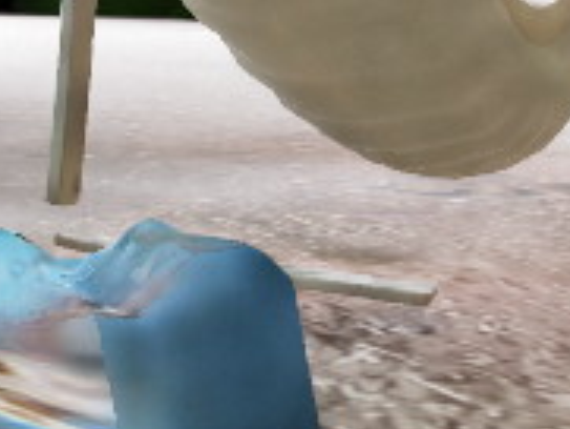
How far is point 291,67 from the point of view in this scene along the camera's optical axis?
0.167 m

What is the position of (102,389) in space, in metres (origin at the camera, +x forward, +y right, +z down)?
(0.195, -0.035, 0.034)

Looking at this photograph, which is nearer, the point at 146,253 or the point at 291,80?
the point at 291,80

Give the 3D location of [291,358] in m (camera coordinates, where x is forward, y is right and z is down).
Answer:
(0.221, 0.001, 0.030)

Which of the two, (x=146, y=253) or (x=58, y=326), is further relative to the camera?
(x=146, y=253)

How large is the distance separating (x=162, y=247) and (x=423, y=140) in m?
0.056

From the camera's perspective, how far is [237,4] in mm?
149

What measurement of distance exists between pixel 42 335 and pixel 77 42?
14.8cm

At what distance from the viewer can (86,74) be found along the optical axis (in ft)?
1.074

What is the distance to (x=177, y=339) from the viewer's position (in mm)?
200

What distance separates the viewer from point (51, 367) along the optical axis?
0.642ft

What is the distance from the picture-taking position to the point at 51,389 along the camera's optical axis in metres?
0.198

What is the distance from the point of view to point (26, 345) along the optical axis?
196 mm

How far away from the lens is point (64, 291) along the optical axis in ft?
0.670

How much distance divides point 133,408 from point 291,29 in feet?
0.270

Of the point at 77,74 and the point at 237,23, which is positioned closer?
the point at 237,23
